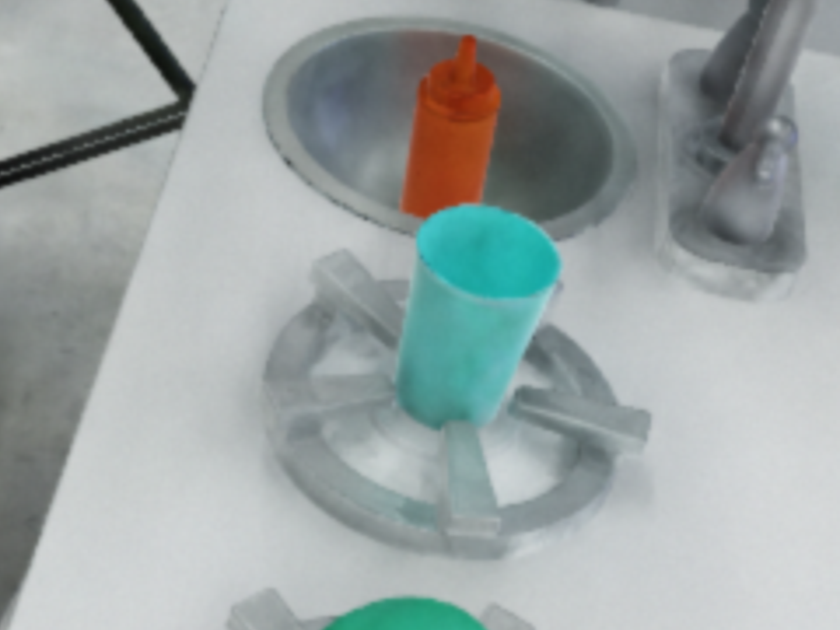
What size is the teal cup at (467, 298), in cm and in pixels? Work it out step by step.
Real size ≈ 7.9 cm
Opposite edges: (413, 419), (508, 210)
Size in pixels = √((508 - 413)² + (419 - 210)²) = 230 px
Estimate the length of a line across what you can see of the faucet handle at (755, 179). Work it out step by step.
Real size ≈ 5.5 cm
Opposite edges: (725, 241), (787, 117)
Size in pixels = √((787 - 725)² + (241 - 117)²) = 139 px
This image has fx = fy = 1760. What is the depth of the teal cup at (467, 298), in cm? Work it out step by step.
Distance from the camera = focal length × real size / size in pixels = 1760 × 7.9 / 230 = 60.5 cm
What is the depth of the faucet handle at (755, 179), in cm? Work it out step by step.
Distance from the camera = focal length × real size / size in pixels = 1760 × 5.5 / 139 = 69.6 cm
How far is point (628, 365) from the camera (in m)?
0.674
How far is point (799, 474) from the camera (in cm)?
64.4
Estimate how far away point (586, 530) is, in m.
0.612
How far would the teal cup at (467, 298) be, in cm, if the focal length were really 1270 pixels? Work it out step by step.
Distance from the camera = focal length × real size / size in pixels = 1270 × 7.9 / 230 = 43.6 cm
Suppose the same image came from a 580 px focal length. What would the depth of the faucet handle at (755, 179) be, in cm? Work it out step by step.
Distance from the camera = focal length × real size / size in pixels = 580 × 5.5 / 139 = 22.9 cm
